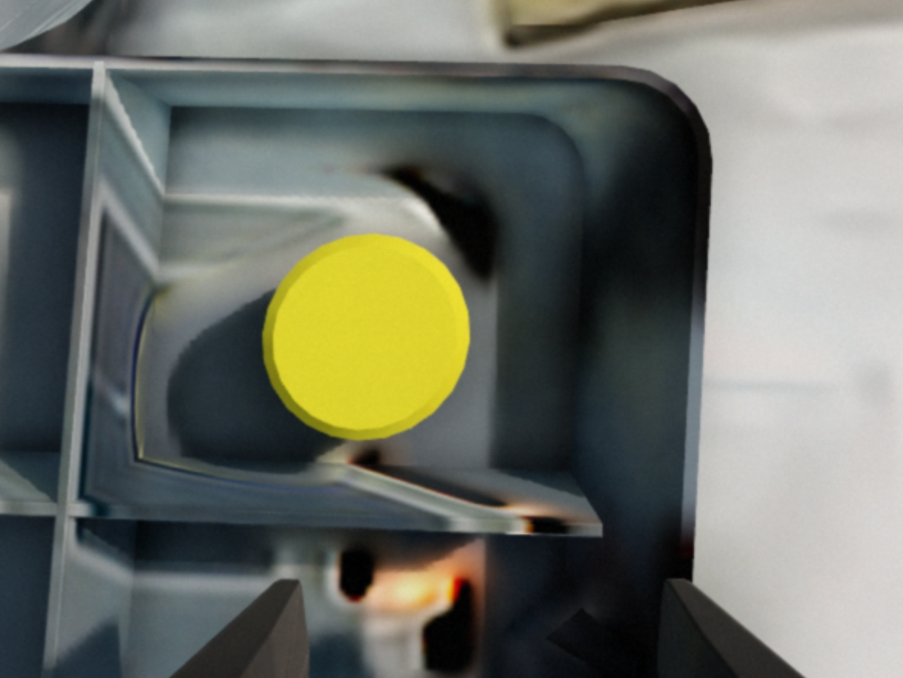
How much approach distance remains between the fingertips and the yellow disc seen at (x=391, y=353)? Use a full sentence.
The approach-axis offset between the TCP and the yellow disc seen at (x=391, y=353) is 1.3 inches.
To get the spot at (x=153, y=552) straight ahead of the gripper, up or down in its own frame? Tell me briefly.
The gripper should go down.
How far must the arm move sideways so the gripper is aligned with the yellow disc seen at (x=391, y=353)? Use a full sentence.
The lateral shift required before the jaws line up with the yellow disc seen at (x=391, y=353) is 0.5 inches left.
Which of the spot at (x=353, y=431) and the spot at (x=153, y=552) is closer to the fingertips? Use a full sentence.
Relative to the fingertips, the closer of the spot at (x=153, y=552) and the spot at (x=353, y=431) is the spot at (x=353, y=431).
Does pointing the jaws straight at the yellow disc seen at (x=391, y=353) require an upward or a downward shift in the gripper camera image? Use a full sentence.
To line up on the yellow disc seen at (x=391, y=353), the camera view shows the gripper should go up.
